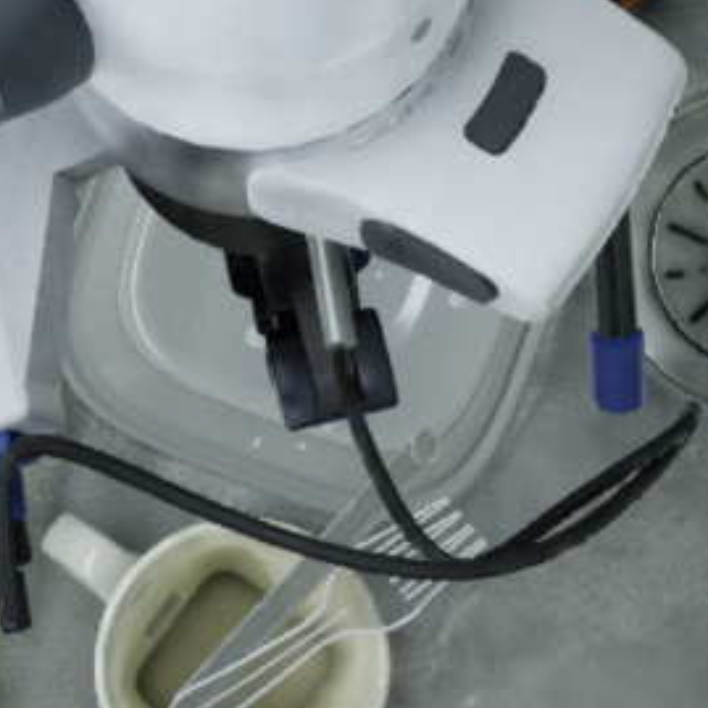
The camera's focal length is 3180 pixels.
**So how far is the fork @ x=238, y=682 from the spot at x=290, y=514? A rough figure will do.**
around 3 inches

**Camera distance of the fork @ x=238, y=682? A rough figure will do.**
around 41 inches

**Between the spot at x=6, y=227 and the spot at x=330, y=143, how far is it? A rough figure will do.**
around 3 inches

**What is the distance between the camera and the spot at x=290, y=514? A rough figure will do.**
around 44 inches

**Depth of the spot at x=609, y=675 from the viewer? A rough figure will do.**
around 44 inches

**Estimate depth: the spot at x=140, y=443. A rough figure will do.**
around 44 inches

